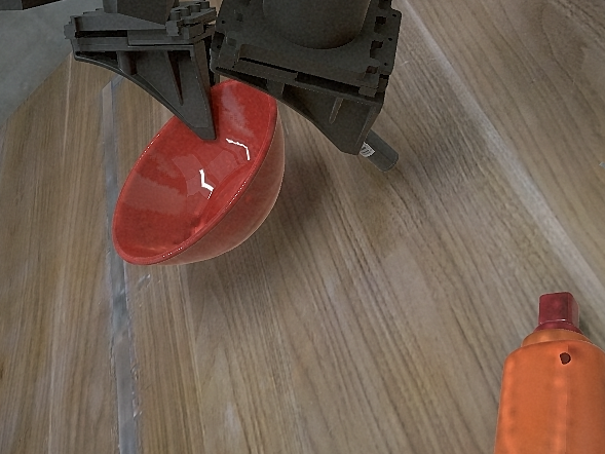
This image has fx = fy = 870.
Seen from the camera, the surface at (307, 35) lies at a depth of 462 millimetres.
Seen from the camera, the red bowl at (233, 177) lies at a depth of 683 millimetres.
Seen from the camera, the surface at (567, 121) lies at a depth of 529 millimetres.
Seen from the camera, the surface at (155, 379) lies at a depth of 688 millimetres.
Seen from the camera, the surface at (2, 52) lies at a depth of 1316 millimetres.
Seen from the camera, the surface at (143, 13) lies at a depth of 448 millimetres.
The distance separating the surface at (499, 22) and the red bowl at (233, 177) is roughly 233 millimetres.
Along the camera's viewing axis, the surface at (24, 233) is 1051 millimetres out.
